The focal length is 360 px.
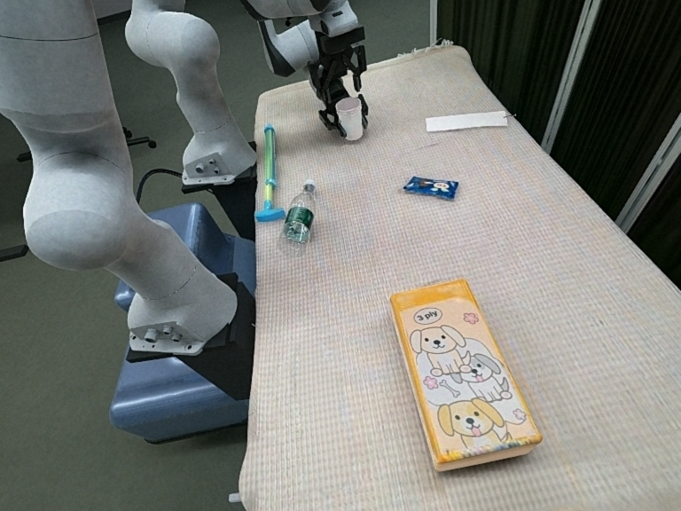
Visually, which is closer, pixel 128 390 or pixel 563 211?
pixel 563 211

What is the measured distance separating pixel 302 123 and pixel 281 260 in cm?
54.3

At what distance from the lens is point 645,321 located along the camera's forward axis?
1.869ft

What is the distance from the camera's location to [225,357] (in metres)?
0.75

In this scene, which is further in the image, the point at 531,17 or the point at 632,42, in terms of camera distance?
the point at 531,17

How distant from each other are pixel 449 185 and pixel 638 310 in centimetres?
41.7

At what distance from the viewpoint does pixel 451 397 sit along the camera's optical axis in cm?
46.9

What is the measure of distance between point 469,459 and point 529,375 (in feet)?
0.61

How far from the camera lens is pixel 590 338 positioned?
0.57 m

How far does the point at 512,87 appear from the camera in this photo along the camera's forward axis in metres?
1.50

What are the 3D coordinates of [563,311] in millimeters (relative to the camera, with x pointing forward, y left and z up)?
(604, -377, -95)

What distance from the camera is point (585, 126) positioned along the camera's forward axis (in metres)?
1.29

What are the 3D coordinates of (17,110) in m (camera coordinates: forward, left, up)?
(0.355, 0.321, 0.144)

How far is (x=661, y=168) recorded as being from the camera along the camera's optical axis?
942 millimetres

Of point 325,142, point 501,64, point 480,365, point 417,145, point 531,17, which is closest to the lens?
point 480,365

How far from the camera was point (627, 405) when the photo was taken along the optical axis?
0.51 meters

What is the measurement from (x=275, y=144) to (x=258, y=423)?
79.5 centimetres
